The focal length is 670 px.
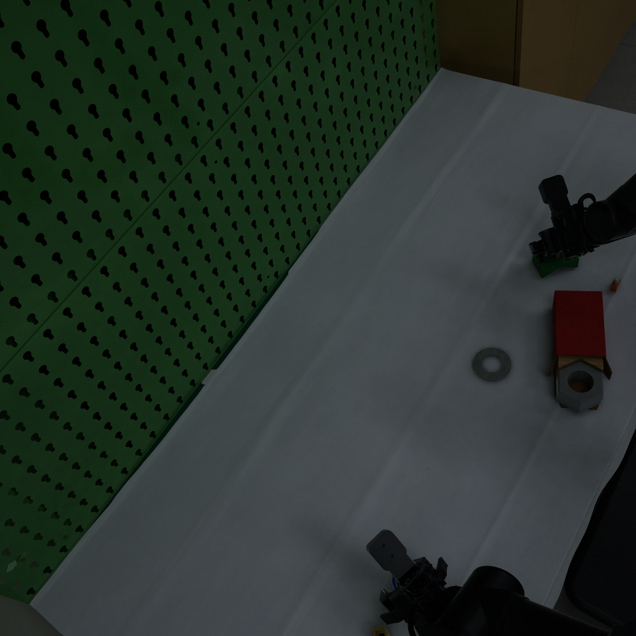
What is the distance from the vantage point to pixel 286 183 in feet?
5.281

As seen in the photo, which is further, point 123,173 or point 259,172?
point 259,172

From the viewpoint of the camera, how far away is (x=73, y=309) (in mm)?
1206

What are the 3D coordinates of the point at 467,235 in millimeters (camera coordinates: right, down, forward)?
(378, -209, 1704)

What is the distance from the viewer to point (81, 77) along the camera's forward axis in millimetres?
1040

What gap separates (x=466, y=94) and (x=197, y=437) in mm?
1249

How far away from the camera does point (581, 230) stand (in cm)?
131.8

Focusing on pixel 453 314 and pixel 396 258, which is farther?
pixel 396 258

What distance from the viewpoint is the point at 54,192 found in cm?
108.0

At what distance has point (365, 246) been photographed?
1753 mm

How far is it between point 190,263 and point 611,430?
0.935 metres

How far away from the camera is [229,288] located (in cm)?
158.1

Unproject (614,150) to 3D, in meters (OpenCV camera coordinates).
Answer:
(0.773, -0.435, 1.753)

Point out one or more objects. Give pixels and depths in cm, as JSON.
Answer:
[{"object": "washer", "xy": [479, 360], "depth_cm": 150.3}, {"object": "gray hex nut", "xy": [566, 375], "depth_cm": 139.4}, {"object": "box", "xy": [574, 321], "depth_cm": 143.8}]

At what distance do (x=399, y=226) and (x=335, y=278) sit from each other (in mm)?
222

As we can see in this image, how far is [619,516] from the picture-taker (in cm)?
182.3

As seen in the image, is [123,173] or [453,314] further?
[453,314]

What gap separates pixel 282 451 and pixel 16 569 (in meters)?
0.581
